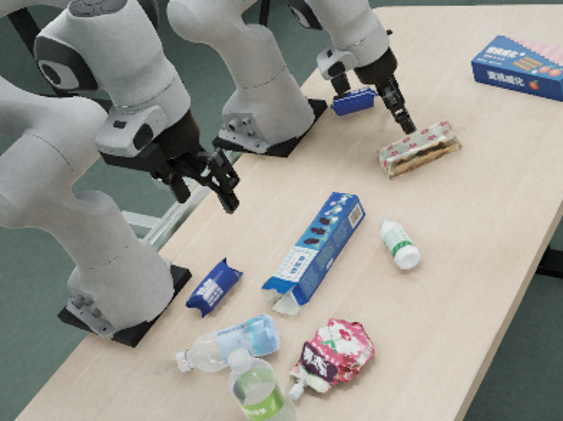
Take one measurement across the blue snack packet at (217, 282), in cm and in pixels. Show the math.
Real span ≈ 8.9 cm
Endpoints: (197, 307), (231, 267)
Span in the image = √((231 − 197)² + (307 − 267)²) = 52 px
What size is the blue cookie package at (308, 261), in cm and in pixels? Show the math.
Real span ≈ 24.6 cm
Endpoints: (272, 310), (358, 197)
Span in the image = √((358 − 272)² + (310 − 197)²) = 142 px
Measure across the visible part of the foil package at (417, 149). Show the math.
Real span ≈ 14.7 cm
Endpoints: (381, 167), (453, 133)
Span in the image = √((453 − 381)² + (167 − 133)²) = 80 px
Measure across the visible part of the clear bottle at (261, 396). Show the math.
Real span ≈ 6.1 cm
Endpoints: (242, 408), (281, 385)
Span in the image = √((281 − 242)² + (408 − 385)²) = 45 px
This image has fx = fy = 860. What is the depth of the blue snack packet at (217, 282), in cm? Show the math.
Distance from the camera = focal length × real span / span in the image = 860 × 8.9 / 52 = 147.2 cm
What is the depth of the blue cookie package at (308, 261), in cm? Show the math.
Distance from the camera = focal length × real span / span in the image = 860 × 24.6 / 142 = 149.0 cm
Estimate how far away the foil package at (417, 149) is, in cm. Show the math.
Distance from the camera = focal length × real span / span in the image = 860 × 14.7 / 80 = 158.0 cm
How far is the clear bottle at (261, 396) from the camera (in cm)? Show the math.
Distance from the camera = focal length × real span / span in the image = 860 × 6.1 / 45 = 116.6 cm
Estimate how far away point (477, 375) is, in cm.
118.2
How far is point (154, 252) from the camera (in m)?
1.530
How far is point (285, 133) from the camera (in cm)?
176.0
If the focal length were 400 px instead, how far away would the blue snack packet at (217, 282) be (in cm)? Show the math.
Distance from the camera = focal length × real span / span in the image = 400 × 8.9 / 52 = 68.5 cm
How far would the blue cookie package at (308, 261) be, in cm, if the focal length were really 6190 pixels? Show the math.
Distance from the camera = focal length × real span / span in the image = 6190 × 24.6 / 142 = 1072.4 cm
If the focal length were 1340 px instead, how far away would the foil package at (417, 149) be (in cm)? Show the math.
Distance from the camera = focal length × real span / span in the image = 1340 × 14.7 / 80 = 246.2 cm
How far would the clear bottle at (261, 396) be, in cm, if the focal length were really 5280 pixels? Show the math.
Distance from the camera = focal length × real span / span in the image = 5280 × 6.1 / 45 = 715.7 cm
